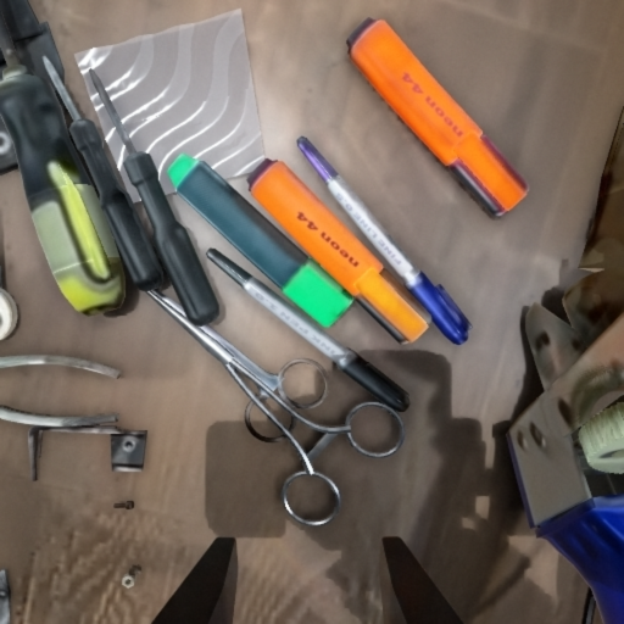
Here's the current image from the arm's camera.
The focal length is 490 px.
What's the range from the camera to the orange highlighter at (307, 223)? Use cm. Looks like 25.3 cm.
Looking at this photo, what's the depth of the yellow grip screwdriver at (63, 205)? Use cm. Its depth is about 23.3 cm.
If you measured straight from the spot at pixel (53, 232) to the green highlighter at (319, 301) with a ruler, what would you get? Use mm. Looks like 134 mm.
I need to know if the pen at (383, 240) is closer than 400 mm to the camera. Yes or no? Yes
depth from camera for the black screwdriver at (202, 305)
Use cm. The black screwdriver at (202, 305) sits about 25.2 cm away.
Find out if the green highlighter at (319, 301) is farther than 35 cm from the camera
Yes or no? No
